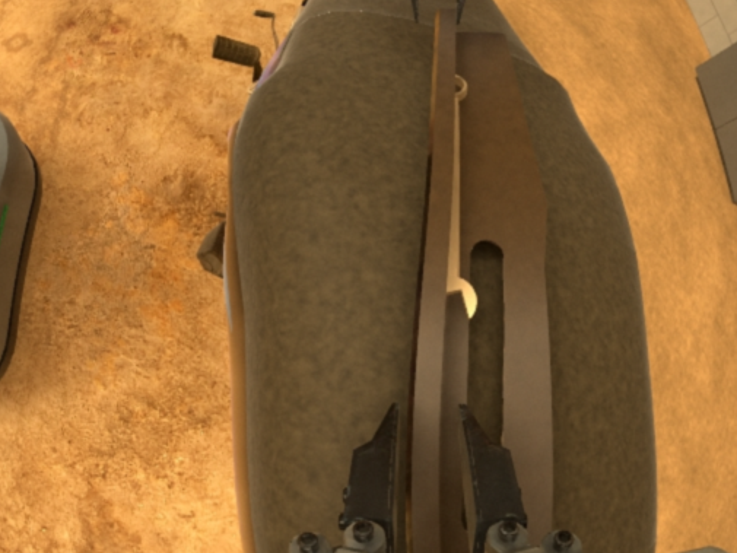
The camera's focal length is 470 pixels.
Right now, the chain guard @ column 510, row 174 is 12.7 cm from the gripper tips.
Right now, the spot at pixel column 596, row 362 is 12.1 cm from the gripper tips.
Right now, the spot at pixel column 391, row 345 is 4.3 cm from the gripper tips.
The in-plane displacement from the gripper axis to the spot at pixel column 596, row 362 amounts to 9.4 cm right and 2.8 cm down.
